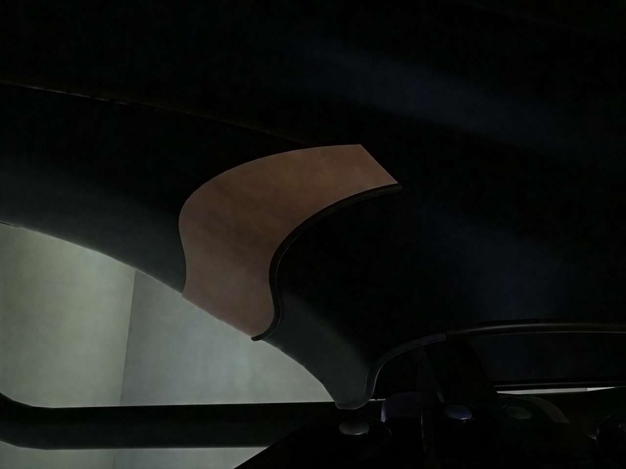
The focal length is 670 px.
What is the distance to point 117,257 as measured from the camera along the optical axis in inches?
6.62

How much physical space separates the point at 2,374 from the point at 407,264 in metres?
0.638

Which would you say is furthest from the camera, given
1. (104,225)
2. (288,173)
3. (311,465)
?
(104,225)

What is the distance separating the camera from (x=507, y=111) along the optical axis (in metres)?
0.139

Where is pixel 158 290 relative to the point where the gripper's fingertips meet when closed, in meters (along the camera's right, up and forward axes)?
(-0.253, -0.046, 0.790)

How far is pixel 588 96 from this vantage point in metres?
0.142

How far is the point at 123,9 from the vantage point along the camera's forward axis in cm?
12.2

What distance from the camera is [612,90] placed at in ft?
0.473

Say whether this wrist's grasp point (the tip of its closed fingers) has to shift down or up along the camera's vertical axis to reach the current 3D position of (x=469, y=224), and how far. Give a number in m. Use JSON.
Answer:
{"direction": "up", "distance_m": 0.036}

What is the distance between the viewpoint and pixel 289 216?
125 millimetres

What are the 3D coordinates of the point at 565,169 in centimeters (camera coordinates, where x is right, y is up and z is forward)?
(5.3, 1.4, 14.1)

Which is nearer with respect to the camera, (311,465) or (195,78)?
(311,465)

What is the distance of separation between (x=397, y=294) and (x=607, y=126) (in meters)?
0.061

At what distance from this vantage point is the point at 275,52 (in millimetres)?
128

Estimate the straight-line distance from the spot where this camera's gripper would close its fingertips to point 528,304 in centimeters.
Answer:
4.4

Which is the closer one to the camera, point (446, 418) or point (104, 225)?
point (446, 418)

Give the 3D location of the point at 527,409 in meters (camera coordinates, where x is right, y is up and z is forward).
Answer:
(0.039, -0.032, 0.122)

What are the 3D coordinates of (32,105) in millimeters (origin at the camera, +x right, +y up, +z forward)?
(-53, 25, 127)

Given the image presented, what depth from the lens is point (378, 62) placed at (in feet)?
0.434

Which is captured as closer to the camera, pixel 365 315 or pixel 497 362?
pixel 365 315

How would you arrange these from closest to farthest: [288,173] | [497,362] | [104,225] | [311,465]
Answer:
[311,465] < [288,173] < [104,225] < [497,362]

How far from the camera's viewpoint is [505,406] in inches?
4.85

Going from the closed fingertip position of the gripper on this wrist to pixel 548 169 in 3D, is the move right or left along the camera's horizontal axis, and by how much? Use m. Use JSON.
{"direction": "right", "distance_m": 0.018}

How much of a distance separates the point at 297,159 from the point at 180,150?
0.022 m

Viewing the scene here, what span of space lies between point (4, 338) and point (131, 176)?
2.007 feet

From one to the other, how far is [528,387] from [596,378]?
20 mm
